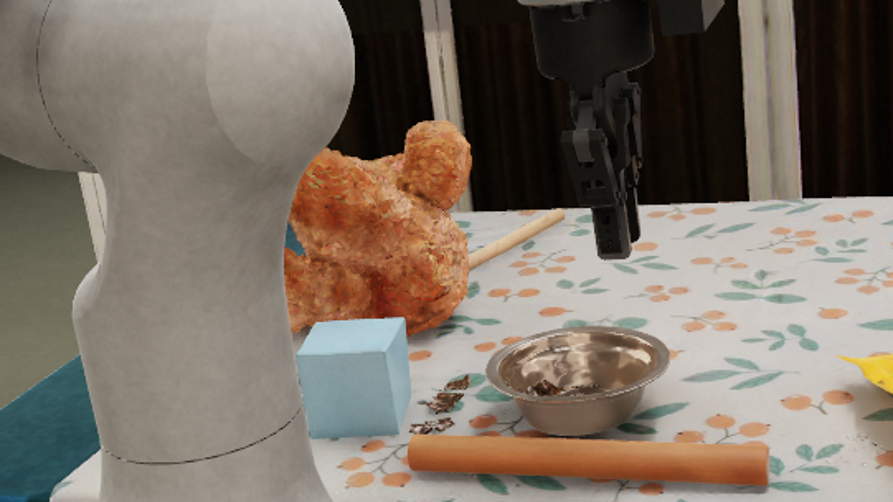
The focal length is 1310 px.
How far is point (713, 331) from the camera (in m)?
1.091
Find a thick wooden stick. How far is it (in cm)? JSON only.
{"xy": [479, 461], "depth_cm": 89.8}
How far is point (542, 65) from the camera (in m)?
0.836
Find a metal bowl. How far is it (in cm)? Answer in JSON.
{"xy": [633, 367], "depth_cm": 99.0}
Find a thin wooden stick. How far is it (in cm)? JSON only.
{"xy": [550, 220], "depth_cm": 143.3}
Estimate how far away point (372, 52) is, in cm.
184.9
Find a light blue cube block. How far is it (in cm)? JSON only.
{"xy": [354, 392], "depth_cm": 98.2}
